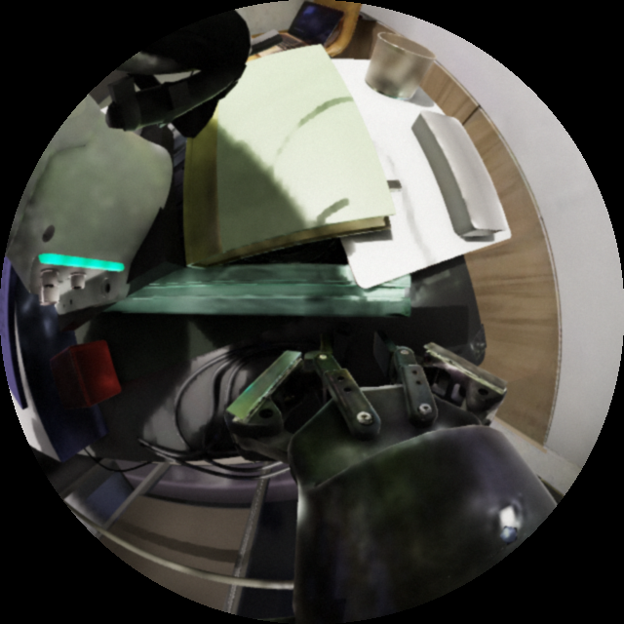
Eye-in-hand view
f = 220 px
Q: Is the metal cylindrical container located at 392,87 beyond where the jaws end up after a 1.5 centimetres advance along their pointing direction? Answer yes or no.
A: Yes
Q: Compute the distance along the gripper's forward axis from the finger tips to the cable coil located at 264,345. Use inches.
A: 0.7 inches or so.
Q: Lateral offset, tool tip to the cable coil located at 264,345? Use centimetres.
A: That's 7.6 centimetres to the left.
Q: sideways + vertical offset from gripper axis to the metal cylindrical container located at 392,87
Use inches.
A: Move 2.1 inches to the right and 10.4 inches up.
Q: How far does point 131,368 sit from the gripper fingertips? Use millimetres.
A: The gap is 260 millimetres.
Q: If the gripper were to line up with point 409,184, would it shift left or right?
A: Right, no doubt.
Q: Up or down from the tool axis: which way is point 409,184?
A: In the gripper's frame, pointing straight at point 409,184 requires the gripper to move up.
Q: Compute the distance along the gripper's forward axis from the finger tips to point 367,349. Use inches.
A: Point 367,349 is 1.2 inches ahead.
